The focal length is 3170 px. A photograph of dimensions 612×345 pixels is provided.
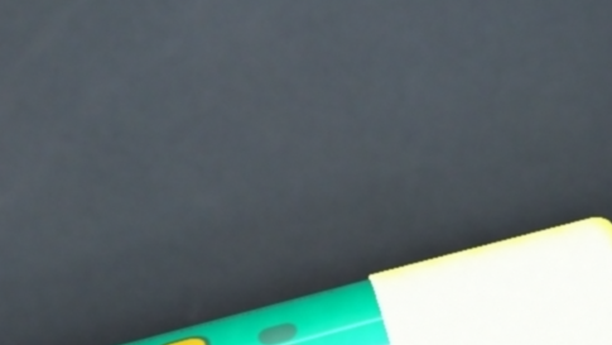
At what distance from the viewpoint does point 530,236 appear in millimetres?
369

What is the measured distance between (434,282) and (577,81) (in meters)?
0.049

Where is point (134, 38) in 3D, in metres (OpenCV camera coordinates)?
(-0.022, -0.017, 0.408)

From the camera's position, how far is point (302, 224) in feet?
1.304

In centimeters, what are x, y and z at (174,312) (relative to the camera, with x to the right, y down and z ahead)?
(-1.6, 1.7, 39.4)

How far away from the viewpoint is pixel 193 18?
408 millimetres

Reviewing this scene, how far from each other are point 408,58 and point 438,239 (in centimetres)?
2.5

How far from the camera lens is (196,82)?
40.5 centimetres

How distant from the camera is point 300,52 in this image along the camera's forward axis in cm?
40.6

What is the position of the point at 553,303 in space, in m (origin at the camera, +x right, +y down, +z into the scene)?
(0.028, 0.015, 0.359)

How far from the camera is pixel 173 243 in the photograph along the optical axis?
398 millimetres

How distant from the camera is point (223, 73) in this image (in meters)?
0.405

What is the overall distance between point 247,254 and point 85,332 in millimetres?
22

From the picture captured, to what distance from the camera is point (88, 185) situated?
401 mm

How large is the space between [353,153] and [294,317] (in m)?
0.041

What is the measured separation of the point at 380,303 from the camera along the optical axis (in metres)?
0.363
